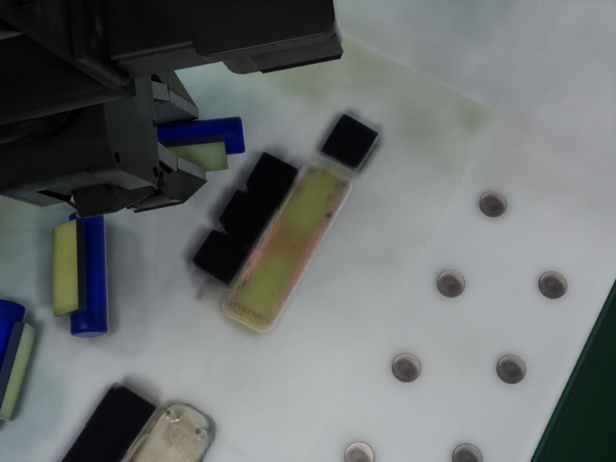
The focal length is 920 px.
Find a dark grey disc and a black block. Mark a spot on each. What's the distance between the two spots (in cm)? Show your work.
Dark grey disc: pixel (553, 282), depth: about 49.2 cm
Black block: pixel (343, 140), depth: about 51.6 cm
Difference across the image: about 13.6 cm
Depth difference = 51.6 - 49.2 = 2.4 cm
Distance = sqrt(difference across the image^2 + depth difference^2) = sqrt(13.6^2 + 2.4^2) = 13.8 cm
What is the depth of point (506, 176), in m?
0.514
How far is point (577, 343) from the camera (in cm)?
48.4
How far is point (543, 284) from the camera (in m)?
0.492
